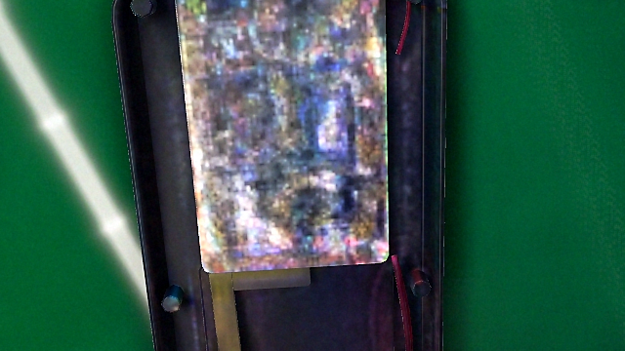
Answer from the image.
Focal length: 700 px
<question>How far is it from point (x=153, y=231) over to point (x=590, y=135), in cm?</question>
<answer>~8.5 centimetres.</answer>
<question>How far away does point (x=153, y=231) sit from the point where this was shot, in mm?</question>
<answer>~130 millimetres.</answer>
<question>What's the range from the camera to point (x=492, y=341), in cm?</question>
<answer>~14.7 centimetres.</answer>
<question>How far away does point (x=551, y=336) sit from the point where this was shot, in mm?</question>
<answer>~147 millimetres.</answer>
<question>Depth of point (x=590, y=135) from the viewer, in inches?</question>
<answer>~5.3 inches.</answer>
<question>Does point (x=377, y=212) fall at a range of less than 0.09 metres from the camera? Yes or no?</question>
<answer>No.</answer>
